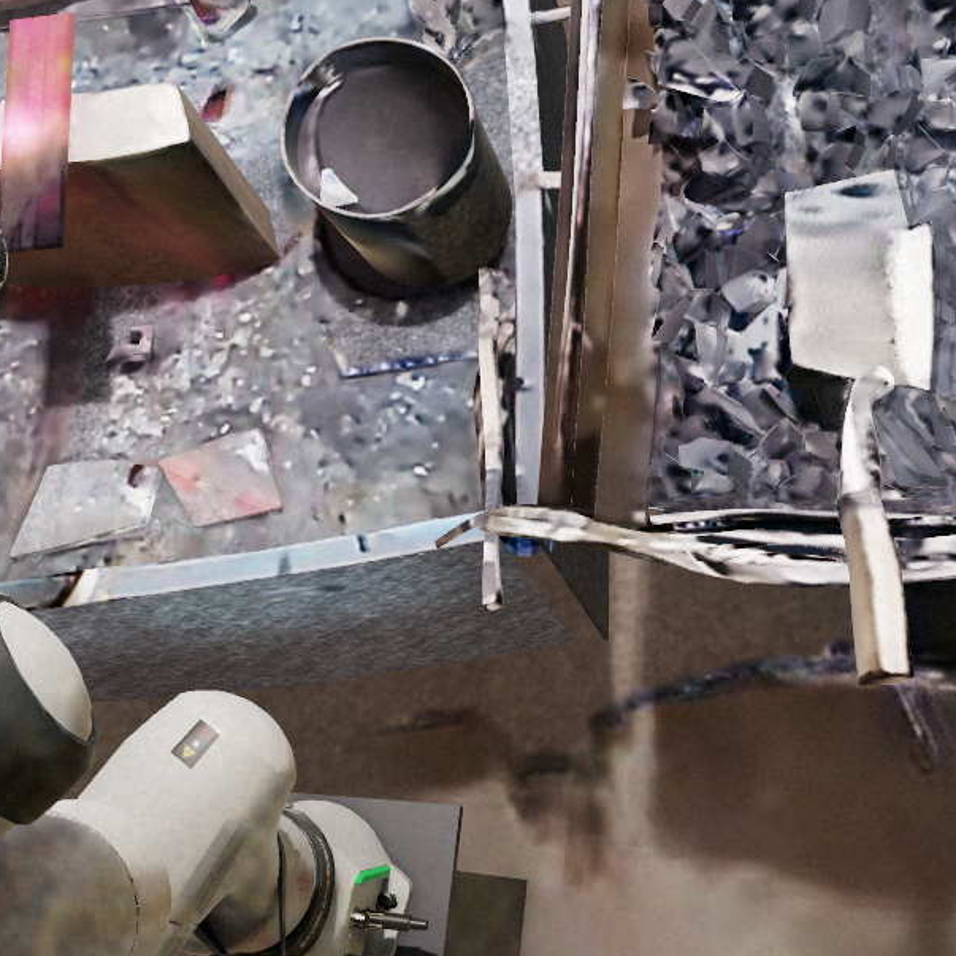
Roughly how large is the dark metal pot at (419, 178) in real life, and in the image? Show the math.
Real size ≈ 26.6 cm
Opposite edges: (315, 61), (495, 253)
Size in pixels = sqrt((495 - 315)^2 + (253 - 61)^2) = 263 px
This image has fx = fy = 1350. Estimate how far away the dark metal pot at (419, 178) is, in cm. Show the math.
Depth = focal length * real size / size in pixels = 1350 * 26.6 / 263 = 136.5 cm
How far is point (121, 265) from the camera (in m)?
1.502
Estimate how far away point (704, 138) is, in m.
1.218
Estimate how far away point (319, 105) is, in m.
1.405
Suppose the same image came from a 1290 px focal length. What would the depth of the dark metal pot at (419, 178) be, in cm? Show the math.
Depth = focal length * real size / size in pixels = 1290 * 26.6 / 263 = 130.5 cm
